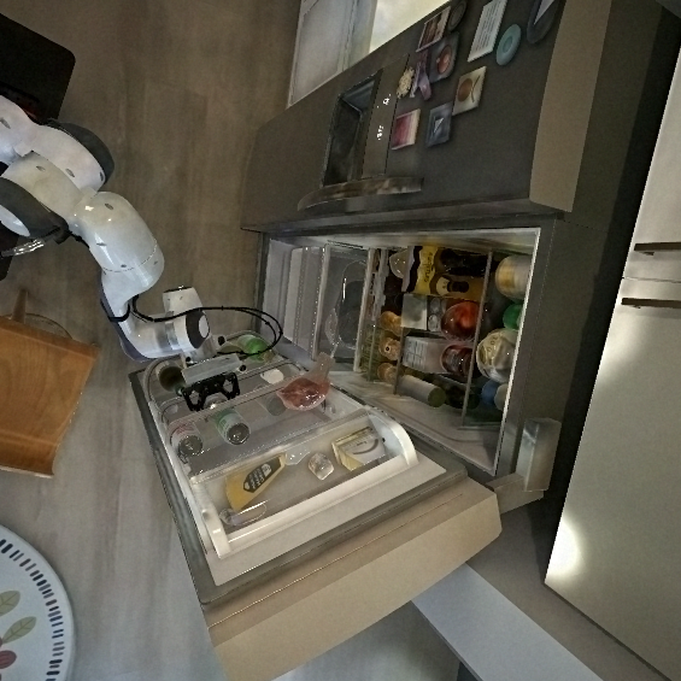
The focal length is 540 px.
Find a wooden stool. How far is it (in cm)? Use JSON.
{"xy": [39, 364], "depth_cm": 156.1}
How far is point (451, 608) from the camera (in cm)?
95.0
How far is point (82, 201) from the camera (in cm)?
89.7
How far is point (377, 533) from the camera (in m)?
0.869
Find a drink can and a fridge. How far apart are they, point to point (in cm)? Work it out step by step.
Drink can: pixel (189, 436), depth ≈ 122.2 cm
Fridge: pixel (327, 153), depth ≈ 146.5 cm
Offset across the image ≈ 80.1 cm
Depth offset = 146.5 - 122.2 = 24.3 cm
Total distance = √(offset across the image² + depth offset²) = √(80.1² + 24.3²) = 83.7 cm
